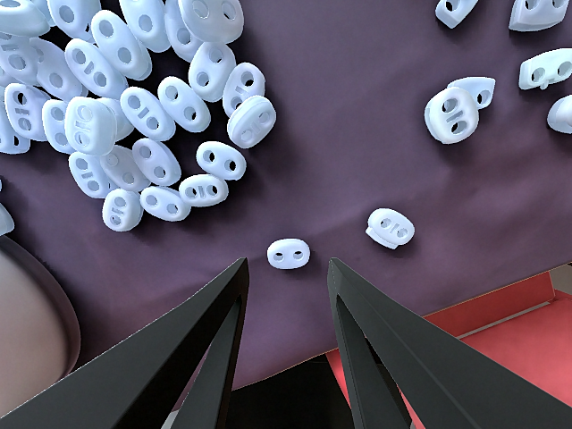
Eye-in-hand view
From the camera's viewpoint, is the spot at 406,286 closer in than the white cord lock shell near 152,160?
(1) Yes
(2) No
2

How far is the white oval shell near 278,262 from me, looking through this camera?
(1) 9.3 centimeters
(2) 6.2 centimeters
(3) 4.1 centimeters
1

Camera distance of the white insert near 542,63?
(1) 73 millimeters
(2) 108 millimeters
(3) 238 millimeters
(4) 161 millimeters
1

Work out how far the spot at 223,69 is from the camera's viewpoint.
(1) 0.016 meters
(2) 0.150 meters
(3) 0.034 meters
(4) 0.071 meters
4

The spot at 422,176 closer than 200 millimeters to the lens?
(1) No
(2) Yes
2

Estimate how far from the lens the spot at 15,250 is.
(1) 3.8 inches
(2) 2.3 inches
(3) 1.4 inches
1

